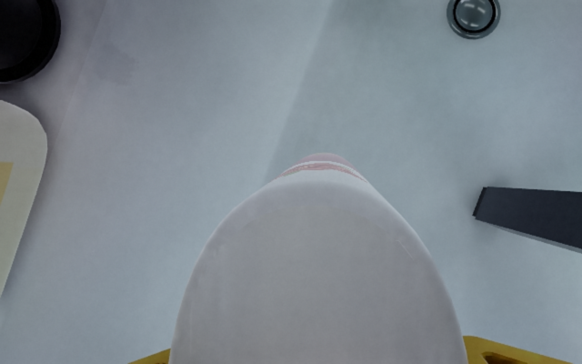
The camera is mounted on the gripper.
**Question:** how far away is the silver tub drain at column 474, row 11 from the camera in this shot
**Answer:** Around 66 cm

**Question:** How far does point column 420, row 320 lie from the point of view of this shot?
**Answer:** Around 6 cm

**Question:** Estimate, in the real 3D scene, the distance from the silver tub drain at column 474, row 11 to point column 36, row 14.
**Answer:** Around 57 cm

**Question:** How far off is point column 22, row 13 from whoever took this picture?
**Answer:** Around 19 cm

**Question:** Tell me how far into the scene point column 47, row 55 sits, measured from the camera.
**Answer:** Around 21 cm

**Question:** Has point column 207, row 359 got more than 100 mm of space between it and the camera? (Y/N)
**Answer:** N

